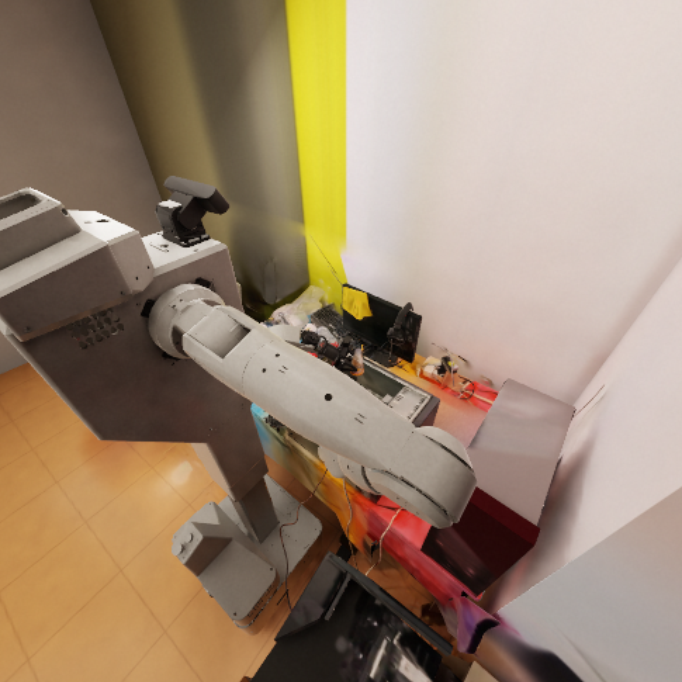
Query: How far is the large plastic bag seen at x=305, y=301 from where the picture was taken in centimetres?
Result: 191
Query: Are the camera and the black monitor seen at x=378, y=317 more than 200 cm apart? True or false?
Result: False.
Query: Okay, the large box seen at x=523, y=450 versus the spot at pixel x=324, y=435: which one's closer to the camera?
Result: spot at pixel x=324, y=435
Query: Judging by depth only, is the spot at pixel x=348, y=141 nearer to the viewer than the spot at pixel x=117, y=228? True or false?
Result: False.
Query: Please identify which of the spot at pixel x=605, y=328 and the spot at pixel x=463, y=258 is nearest the camera.
Result: spot at pixel x=605, y=328
Query: Camera-to-spot at pixel x=409, y=577 range in centimetres?
Result: 155
Query: I need to know: is the spot at pixel x=383, y=580 over 100 cm from the camera? True or false?
Result: True.
